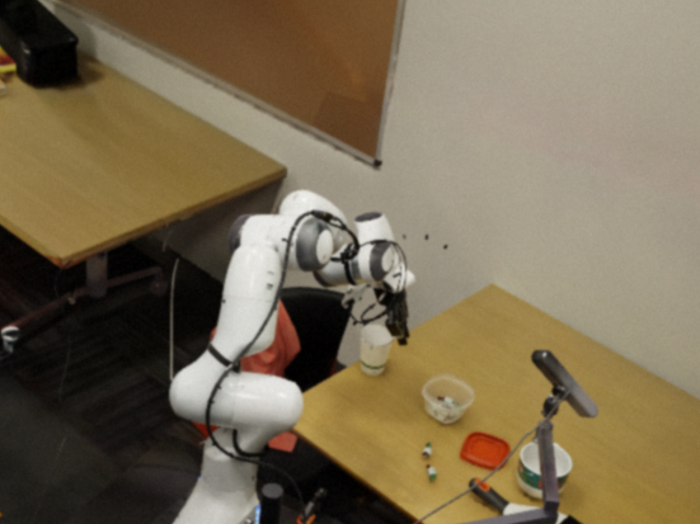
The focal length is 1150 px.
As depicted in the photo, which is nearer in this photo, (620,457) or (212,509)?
(212,509)

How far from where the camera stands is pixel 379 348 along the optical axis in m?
2.914

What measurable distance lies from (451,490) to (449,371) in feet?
1.458

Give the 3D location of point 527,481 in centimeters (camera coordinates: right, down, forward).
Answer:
(40.6, 50.2, 262.4)

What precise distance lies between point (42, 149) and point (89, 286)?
57.8 centimetres

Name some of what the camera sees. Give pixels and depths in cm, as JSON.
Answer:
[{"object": "white paper cup", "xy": [383, 339], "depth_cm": 299.0}, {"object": "red lid", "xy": [480, 456], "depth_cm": 274.9}, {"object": "black container", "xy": [38, 55], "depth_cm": 409.9}, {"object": "clear bowl", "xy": [465, 392], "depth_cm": 287.0}]

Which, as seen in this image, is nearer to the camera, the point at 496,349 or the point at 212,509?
the point at 212,509

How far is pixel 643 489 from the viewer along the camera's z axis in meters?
2.724

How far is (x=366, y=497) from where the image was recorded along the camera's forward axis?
2.977 meters

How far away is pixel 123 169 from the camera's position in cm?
371.1

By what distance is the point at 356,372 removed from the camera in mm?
2978

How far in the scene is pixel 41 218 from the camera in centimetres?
340.4

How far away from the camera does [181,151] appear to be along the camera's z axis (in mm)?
3859

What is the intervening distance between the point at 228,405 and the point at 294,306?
98.6 centimetres

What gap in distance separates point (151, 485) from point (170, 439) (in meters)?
0.153

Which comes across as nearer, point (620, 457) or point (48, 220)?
point (620, 457)

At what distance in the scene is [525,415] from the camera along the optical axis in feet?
9.532

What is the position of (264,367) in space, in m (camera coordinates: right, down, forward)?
(-0.222, 0.275, 3.012)
